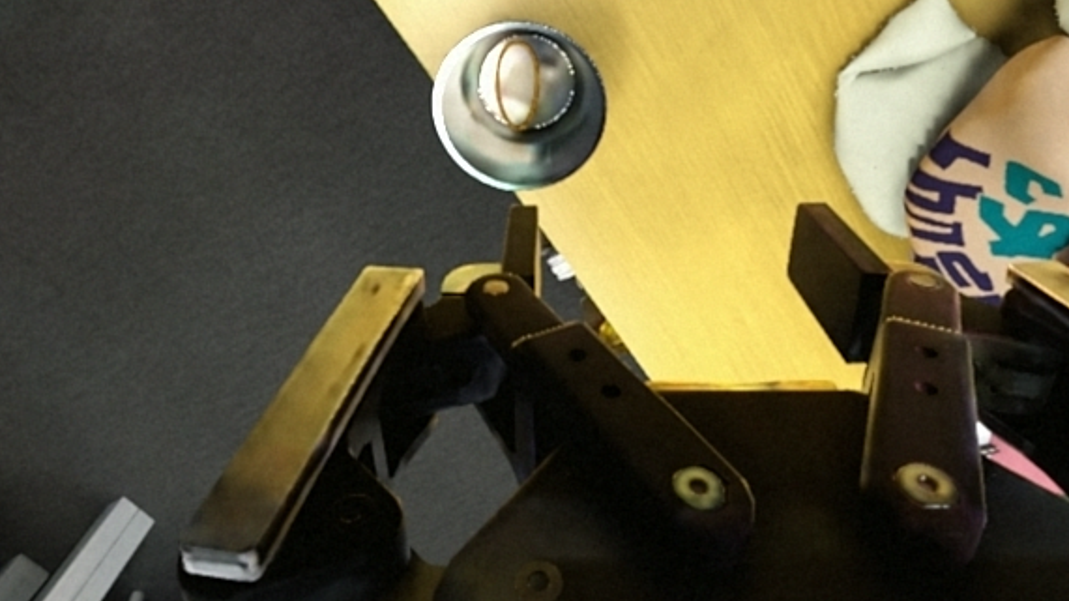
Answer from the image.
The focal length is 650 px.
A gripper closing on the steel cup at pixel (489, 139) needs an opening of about 0.079 m.
